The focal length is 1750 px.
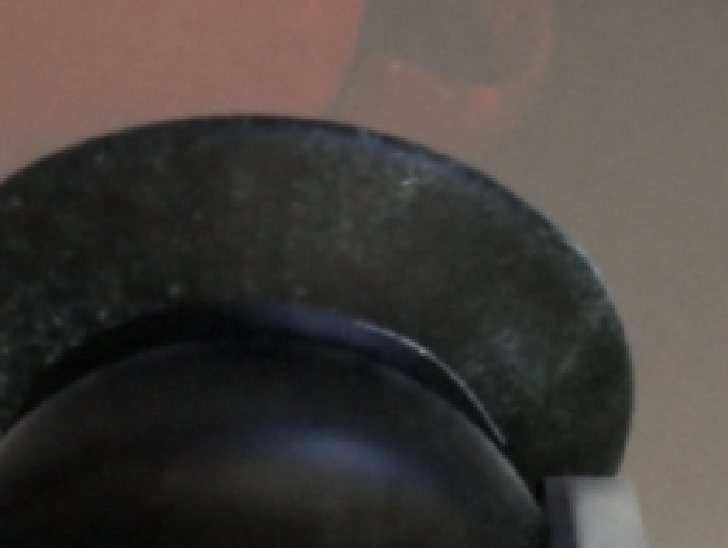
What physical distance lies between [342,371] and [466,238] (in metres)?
0.01

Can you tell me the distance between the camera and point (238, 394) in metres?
0.11

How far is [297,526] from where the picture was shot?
111 millimetres

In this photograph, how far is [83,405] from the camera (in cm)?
11.5

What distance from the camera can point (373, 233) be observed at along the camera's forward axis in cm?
12.4

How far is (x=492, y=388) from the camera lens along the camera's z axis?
13.1 cm

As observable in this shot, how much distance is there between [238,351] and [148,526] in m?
0.01

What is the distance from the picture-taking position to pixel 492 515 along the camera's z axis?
0.12 meters

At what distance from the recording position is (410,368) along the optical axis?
127 mm

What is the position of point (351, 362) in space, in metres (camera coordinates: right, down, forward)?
(-0.001, 0.006, 0.119)

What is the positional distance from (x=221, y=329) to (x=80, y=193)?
14 mm

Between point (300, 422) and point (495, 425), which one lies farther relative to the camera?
point (495, 425)

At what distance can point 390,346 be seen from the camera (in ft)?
0.41

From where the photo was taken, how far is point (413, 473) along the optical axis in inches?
4.44

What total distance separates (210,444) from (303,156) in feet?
0.07

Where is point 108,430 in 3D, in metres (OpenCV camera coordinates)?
(-0.016, 0.010, 0.112)

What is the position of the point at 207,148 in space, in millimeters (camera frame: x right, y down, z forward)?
(-11, -9, 122)
